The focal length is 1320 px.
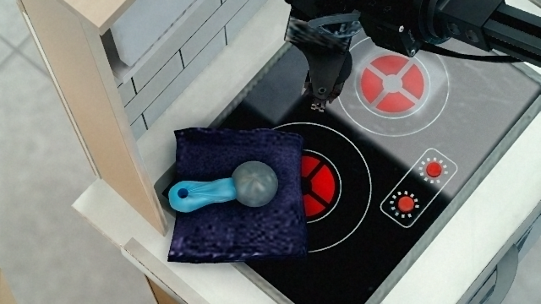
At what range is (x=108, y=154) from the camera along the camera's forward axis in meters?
0.919

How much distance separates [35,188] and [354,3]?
1.023 metres

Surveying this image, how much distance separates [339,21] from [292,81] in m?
0.249

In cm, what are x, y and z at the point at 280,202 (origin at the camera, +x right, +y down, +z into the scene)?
(0.7, 3.9, 101.5)

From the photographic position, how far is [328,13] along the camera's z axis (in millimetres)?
851

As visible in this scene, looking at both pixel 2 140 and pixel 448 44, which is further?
pixel 2 140

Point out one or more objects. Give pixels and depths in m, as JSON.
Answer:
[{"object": "spoon", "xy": [254, 192], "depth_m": 1.007}, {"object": "purple folded towel", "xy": [281, 218], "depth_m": 1.010}]

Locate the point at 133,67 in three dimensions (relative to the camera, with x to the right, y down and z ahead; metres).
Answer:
(-0.079, -0.049, 0.760)

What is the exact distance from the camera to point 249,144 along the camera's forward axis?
1.034m

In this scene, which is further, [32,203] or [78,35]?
[32,203]

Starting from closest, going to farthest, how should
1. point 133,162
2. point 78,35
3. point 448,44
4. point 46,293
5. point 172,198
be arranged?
point 78,35, point 133,162, point 172,198, point 448,44, point 46,293

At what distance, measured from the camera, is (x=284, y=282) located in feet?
3.311

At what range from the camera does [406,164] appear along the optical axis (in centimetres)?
104.0

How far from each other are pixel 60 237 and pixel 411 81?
80.2cm

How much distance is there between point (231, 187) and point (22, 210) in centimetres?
80.9

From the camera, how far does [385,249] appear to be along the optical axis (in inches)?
40.00

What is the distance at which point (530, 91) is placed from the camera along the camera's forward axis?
1059 mm

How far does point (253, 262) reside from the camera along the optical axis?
3.331 ft
